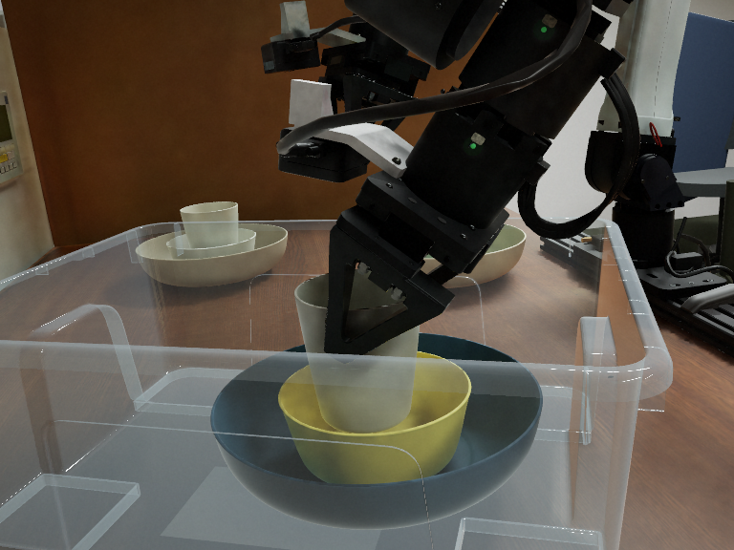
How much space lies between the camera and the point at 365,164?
0.400 meters

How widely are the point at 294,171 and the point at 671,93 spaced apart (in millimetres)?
465

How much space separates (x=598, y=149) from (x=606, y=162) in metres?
0.022

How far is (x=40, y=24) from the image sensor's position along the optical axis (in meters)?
1.066

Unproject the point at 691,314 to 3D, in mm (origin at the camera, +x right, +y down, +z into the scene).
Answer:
(295, 36, 611)

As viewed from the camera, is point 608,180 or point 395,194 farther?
point 608,180

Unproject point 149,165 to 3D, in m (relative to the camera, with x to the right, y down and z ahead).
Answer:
(-0.374, -0.188, 1.158)

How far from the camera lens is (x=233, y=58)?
112.9cm

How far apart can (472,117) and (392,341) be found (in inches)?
5.07

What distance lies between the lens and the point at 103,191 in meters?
1.159

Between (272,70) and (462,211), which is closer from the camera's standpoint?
(462,211)

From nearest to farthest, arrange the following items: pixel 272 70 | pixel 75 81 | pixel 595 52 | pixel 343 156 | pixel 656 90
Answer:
pixel 595 52, pixel 343 156, pixel 272 70, pixel 656 90, pixel 75 81

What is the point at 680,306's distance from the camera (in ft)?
2.075

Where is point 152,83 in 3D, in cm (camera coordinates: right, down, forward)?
(-35.7, -31.9, 112.0)

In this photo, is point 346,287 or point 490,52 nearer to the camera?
point 490,52

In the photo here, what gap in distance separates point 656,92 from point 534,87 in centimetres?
42.2

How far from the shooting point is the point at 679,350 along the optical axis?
1.917 feet

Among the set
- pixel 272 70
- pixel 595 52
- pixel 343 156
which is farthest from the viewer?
pixel 272 70

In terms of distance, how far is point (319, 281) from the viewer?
42.6 centimetres

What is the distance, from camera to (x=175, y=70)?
1.119 metres

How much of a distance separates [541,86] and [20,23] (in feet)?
3.370

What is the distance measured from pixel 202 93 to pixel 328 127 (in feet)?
3.139

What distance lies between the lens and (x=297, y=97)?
35.6 centimetres
